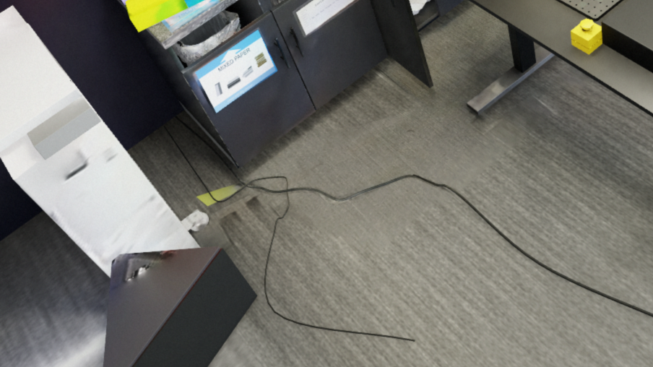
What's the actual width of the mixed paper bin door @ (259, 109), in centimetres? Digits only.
40
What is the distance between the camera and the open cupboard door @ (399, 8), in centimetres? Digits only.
304
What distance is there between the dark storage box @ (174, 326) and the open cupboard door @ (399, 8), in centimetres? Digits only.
140
